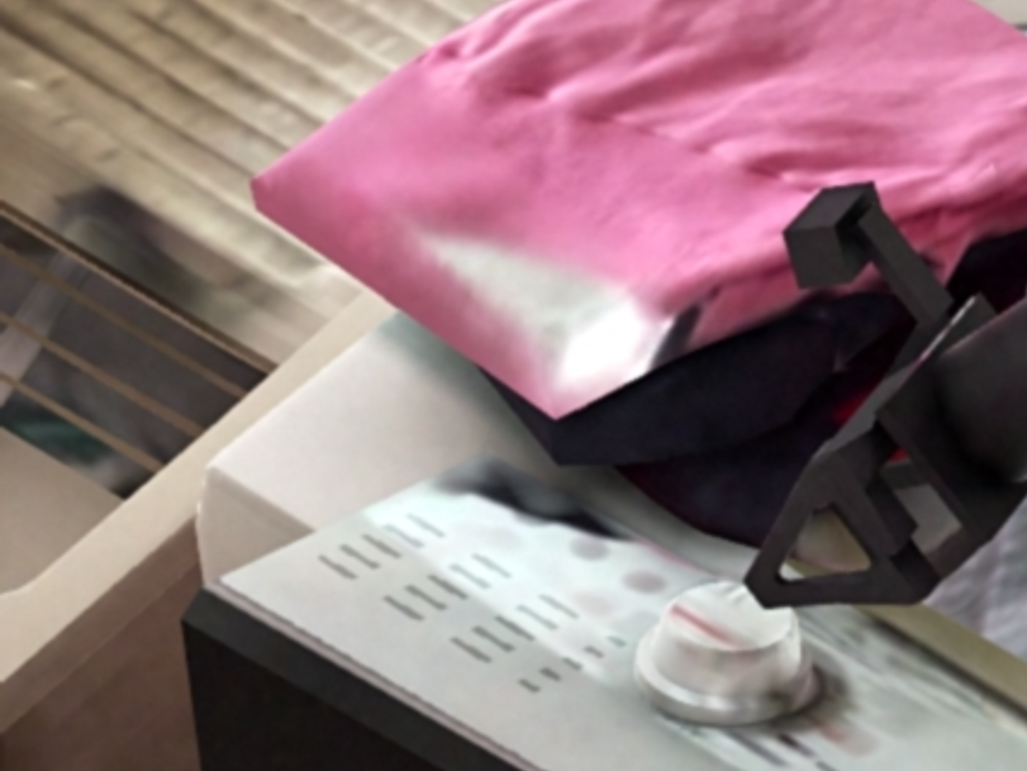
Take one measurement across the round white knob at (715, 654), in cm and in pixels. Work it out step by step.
Physical span ≈ 6.8 cm
Edge pixels: (636, 654), (809, 654)
Span in the image = 809 - 636 = 173 px
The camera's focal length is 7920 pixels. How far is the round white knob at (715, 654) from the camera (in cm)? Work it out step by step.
Distance = focal length * physical span / span in the image = 7920 * 6.8 / 173 = 311.3 cm
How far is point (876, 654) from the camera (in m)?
3.104
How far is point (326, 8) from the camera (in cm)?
373.9
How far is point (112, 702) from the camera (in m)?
3.438
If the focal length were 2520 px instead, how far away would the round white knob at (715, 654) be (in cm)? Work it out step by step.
Distance = focal length * physical span / span in the image = 2520 * 6.8 / 173 = 99.1 cm
